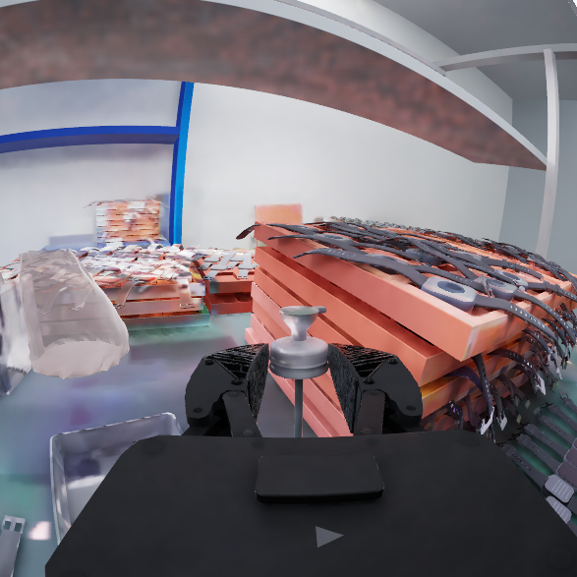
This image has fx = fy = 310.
Query: What's the difference between how far the translucent plastic bag at (98, 340) is and how far the watches at (488, 419) is from the camera?
Result: Subtracting the depth of the watches at (488, 419) from that of the translucent plastic bag at (98, 340) gives 188 millimetres.
Query: What's the difference between how far the watch at (543, 481) is and how far the spot at (464, 496) is from the camera?
Result: Subtracting the depth of the spot at (464, 496) from that of the watch at (543, 481) gives 191 millimetres.
Query: What's the difference between how far the spot at (322, 51) is and how far the spot at (409, 283) is from the camera?
Result: Subtracting the depth of the spot at (409, 283) from that of the spot at (322, 51) gives 107 millimetres.
Query: What's the difference between how far the spot at (52, 448) is and how far the spot at (253, 523) is from the camera?
Result: Subtracting the depth of the spot at (253, 523) from that of the spot at (52, 448) gives 176 millimetres.
Query: Estimate the camera's range to the spot at (280, 243).
Result: The depth of the spot at (280, 243) is 378 millimetres.
Query: Find the distance between the spot at (291, 14) and the camera.
Result: The spot at (291, 14) sits 262 millimetres from the camera.
Query: Checking: how far is the translucent plastic bag at (98, 340) from the watch at (543, 481)?
Result: The straight-line distance between the translucent plastic bag at (98, 340) and the watch at (543, 481) is 603 millimetres.
Query: From the watches at (488, 419), how far is the spot at (253, 523)?
Result: As the crow flies, the watches at (488, 419) to the spot at (253, 523) is 231 millimetres.
